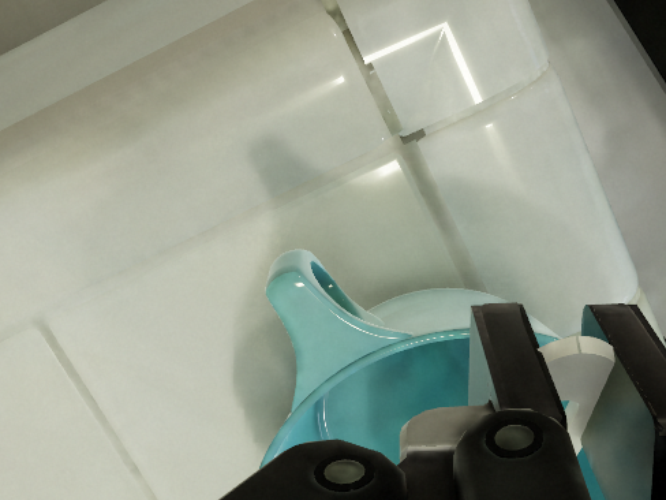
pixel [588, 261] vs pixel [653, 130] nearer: pixel [588, 261]
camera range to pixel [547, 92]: 30 cm
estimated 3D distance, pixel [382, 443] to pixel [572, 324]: 6 cm
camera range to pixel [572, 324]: 31 cm
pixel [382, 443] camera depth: 32 cm
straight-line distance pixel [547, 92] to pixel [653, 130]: 100 cm
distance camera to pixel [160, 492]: 33 cm
